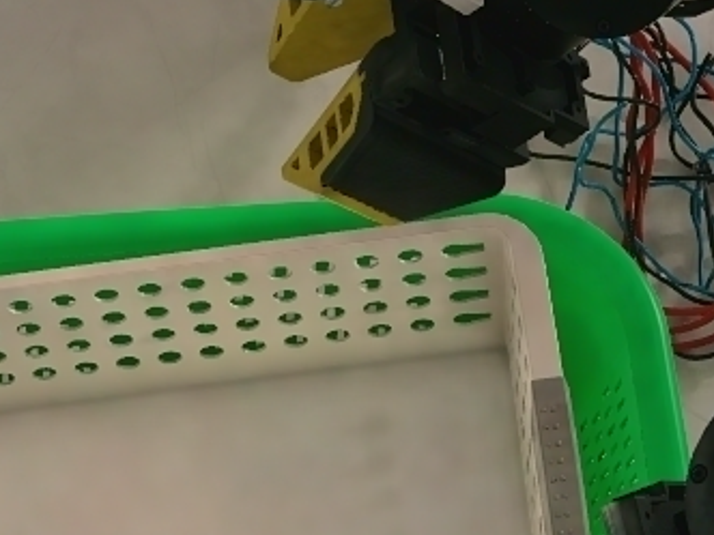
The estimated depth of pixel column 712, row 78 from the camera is 1.44 m.
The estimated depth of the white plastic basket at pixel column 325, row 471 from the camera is 1.30 m.
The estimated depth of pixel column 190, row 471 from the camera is 1.30 m.
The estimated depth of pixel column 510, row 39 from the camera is 1.13 m.
